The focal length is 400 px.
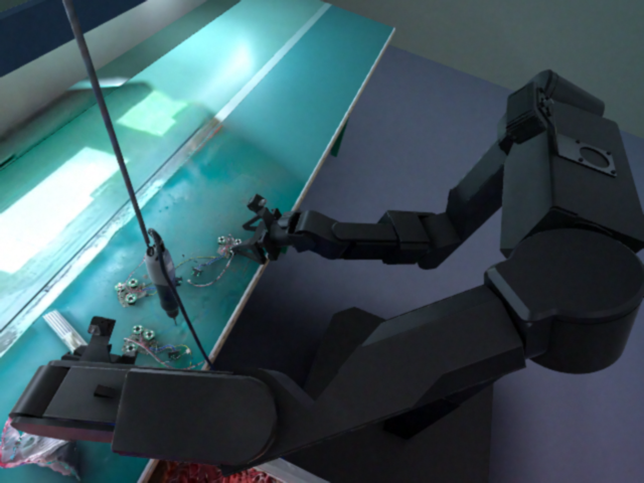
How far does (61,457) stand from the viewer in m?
0.583

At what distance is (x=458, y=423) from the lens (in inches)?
51.10

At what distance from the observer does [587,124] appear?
581 mm

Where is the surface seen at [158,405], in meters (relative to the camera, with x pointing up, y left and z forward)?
(-0.164, 0.164, 0.406)

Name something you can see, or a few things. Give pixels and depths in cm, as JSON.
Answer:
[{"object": "aluminium heat sink bar", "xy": [60, 325], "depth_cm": 73.3}, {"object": "screwdriver cable", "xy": [167, 278], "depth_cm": 55.4}, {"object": "circuit board", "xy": [128, 290], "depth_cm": 80.5}]

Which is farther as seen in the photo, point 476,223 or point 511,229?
point 476,223

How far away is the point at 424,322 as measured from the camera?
419 mm

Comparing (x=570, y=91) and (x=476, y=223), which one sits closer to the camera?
(x=570, y=91)

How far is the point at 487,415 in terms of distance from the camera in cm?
133.5

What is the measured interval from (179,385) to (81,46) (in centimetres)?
31.6

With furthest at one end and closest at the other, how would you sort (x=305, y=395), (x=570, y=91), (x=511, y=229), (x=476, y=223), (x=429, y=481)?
(x=429, y=481) → (x=476, y=223) → (x=570, y=91) → (x=511, y=229) → (x=305, y=395)

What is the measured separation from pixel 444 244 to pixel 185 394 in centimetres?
65.5

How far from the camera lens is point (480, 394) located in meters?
1.374

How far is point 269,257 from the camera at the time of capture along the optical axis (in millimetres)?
850

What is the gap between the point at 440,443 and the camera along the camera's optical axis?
4.092 ft

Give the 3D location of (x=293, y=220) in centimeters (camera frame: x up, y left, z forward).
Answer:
(4.3, 5.9, 83.8)

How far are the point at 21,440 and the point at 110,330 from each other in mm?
186

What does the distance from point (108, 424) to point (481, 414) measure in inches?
48.44
